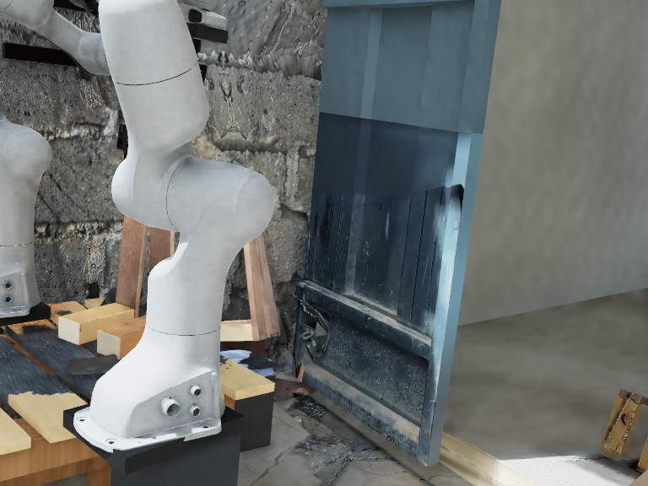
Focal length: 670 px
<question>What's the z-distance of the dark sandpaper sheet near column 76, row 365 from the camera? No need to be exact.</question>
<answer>Roughly 1.3 meters.</answer>
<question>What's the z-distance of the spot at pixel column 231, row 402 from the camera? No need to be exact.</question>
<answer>Roughly 1.3 meters.</answer>
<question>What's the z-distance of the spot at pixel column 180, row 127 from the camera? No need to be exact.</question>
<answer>Roughly 0.8 meters.</answer>
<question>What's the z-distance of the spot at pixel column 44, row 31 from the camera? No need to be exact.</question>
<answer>Roughly 1.4 meters.</answer>
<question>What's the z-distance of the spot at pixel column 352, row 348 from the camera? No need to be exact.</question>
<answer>Roughly 2.0 meters.</answer>
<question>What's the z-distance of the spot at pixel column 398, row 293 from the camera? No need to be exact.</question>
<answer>Roughly 1.8 meters.</answer>
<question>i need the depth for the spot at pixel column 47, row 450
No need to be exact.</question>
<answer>Roughly 1.0 meters.</answer>
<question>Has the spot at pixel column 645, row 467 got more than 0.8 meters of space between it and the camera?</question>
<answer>Yes.</answer>
